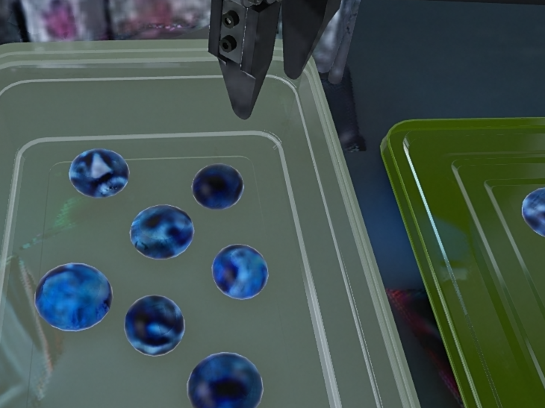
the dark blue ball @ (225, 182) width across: 25 mm
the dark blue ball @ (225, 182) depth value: 310 mm
